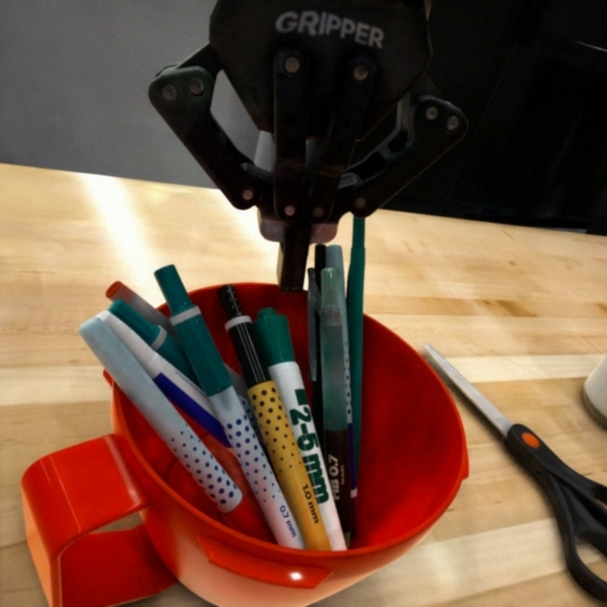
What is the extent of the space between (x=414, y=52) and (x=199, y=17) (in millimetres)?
1206

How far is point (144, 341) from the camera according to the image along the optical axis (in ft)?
0.59

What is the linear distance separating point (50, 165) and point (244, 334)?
1.55 metres

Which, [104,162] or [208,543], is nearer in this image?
[208,543]

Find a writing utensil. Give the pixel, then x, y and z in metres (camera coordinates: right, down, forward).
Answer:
(325, 303), at (0.010, 0.000, 0.233)

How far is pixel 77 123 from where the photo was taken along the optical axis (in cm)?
142.3

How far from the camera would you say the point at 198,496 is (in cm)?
23.6

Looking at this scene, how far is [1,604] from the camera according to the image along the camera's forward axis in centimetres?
18.2

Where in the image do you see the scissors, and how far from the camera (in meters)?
(572, 486), 0.290 meters

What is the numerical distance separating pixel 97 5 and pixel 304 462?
4.608ft

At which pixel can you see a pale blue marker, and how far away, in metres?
(141, 393), 0.168 metres

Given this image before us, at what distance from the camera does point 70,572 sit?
17.5 centimetres

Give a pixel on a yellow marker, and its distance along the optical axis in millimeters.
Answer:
[303,506], 199 millimeters

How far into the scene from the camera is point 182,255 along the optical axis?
0.40m

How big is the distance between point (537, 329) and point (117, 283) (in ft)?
1.30

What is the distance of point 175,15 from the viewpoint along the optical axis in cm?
120.9

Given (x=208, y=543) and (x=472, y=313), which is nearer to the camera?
(x=208, y=543)

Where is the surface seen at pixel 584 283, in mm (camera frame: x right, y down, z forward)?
(326, -23, 582)

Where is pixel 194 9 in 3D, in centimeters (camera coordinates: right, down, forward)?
(-25.8, -69.9, 119.0)

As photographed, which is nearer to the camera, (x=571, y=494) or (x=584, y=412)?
(x=571, y=494)

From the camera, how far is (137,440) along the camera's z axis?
0.21 metres
